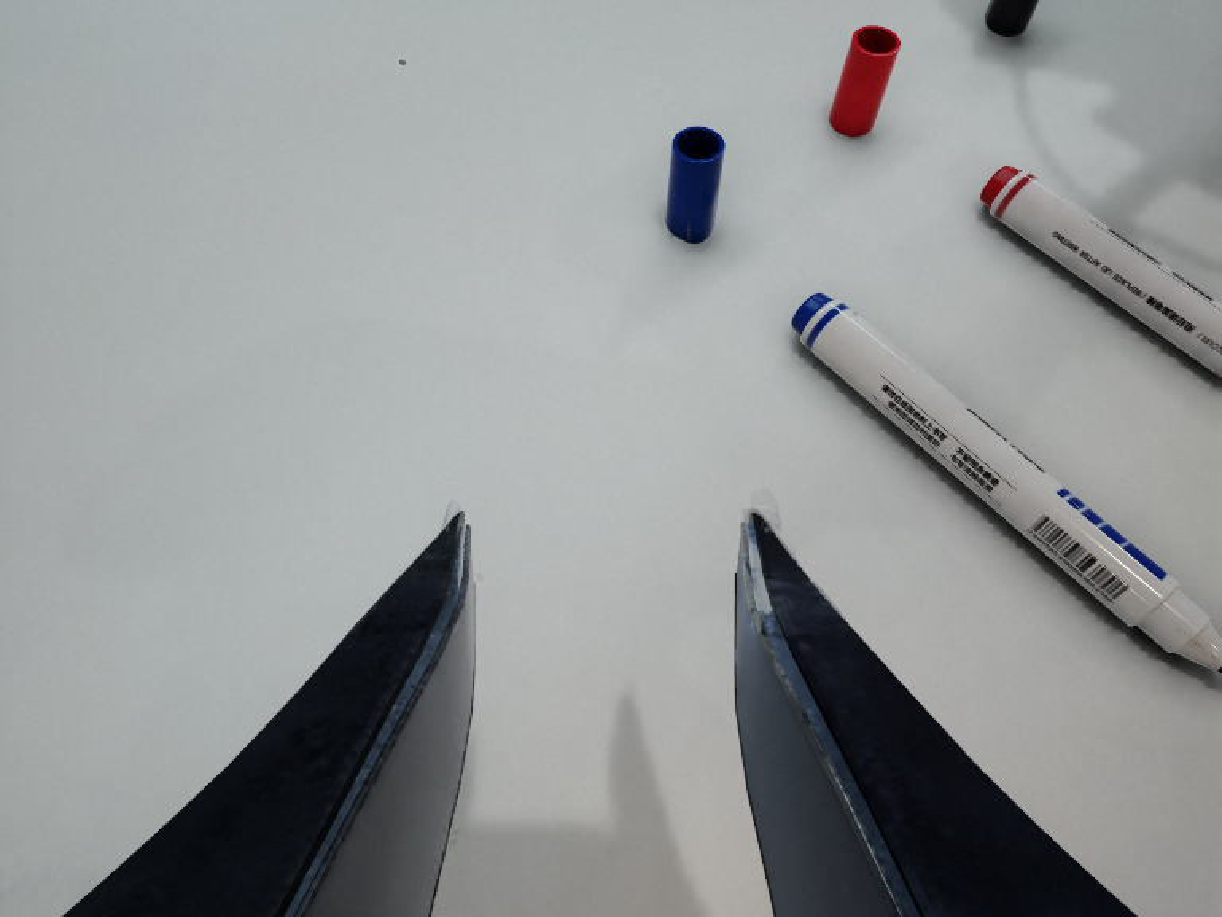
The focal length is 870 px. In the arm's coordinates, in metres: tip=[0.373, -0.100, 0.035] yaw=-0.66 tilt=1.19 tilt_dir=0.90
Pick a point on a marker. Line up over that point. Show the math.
Marker: pixel (952, 433)
Spot straight below the gripper: (604, 730)
Error right in the picture ≈ 0.087 m
Error up in the picture ≈ 0.069 m
Picture right, in the arm's axes = (cos(yaw), sin(yaw)) = (cos(-0.66), sin(-0.66)) = (0.790, -0.613)
Picture up, in the arm's axes = (-sin(yaw), cos(yaw)) = (0.613, 0.790)
Move = error right × picture right + error up × picture up = 0.087 × (0.790, -0.613) + 0.069 × (0.613, 0.790) = (0.111, 0.001) m
Target = tip + move = (0.373, -0.100) + (0.111, 0.001) = (0.484, -0.099) m
Length of the move = √(0.111² + 0.001²) = 0.111 m
Lined up before moving (within 0.02 m)? 0.111 ≥ 0.02, so no
